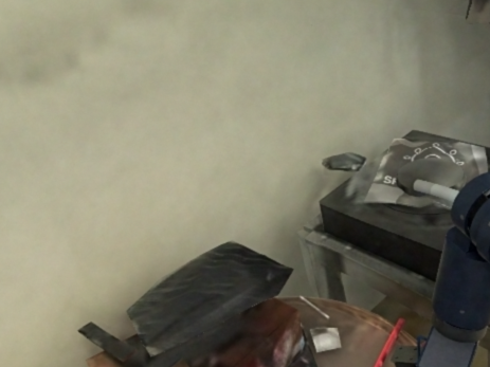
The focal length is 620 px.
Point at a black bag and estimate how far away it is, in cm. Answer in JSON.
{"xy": [166, 319], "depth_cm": 86.1}
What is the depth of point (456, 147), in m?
1.172
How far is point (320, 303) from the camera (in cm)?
109.4
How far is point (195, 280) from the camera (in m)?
0.914
